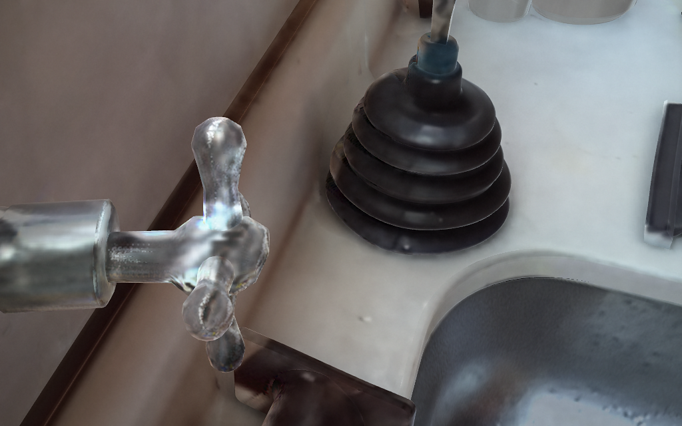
I want to know how far the tap handle near x=223, y=266 is from the spot at x=259, y=202. [centimetres] I'd say 27.4 centimeters.
I want to know how far the spot at x=38, y=414 is from the black sink plunger near x=425, y=136. [centimetres] I'd say 24.3 centimeters.
I want to know how far the spot at x=140, y=158 is from the spot at x=511, y=58. [centimetres] I'd say 37.1 centimeters.
I want to know how far the spot at x=322, y=276 is from the spot at x=284, y=72. [centimetres] I'd say 11.0 centimeters.
Depth reading at the spot at x=284, y=72? [centimetres] The depth is 49.0 centimeters.
The tap handle near x=223, y=266 or the black sink plunger near x=425, y=136: which one is farther away from the camera? The black sink plunger is deeper.
Looking at this photo, what's the depth of the spot at x=38, y=414? [centimetres] 31.8 centimeters from the camera.
